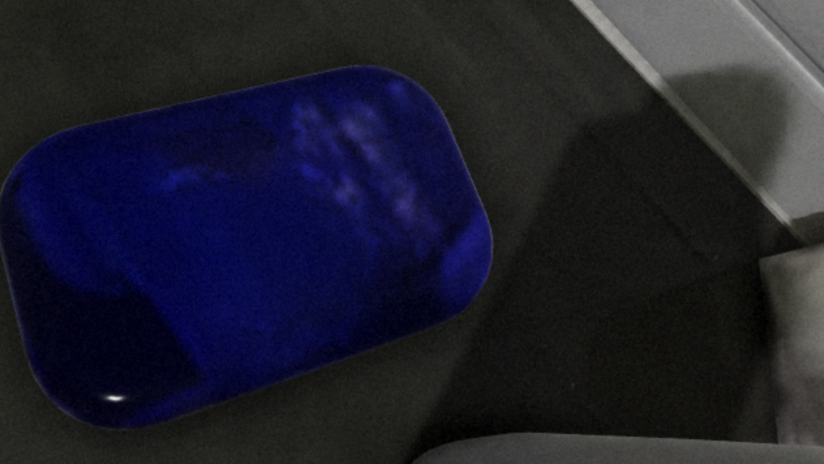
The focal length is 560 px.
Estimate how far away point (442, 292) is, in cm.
12.7
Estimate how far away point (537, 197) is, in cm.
15.9
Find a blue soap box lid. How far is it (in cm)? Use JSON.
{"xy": [204, 222], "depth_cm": 12.3}
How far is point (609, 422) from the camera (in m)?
0.145
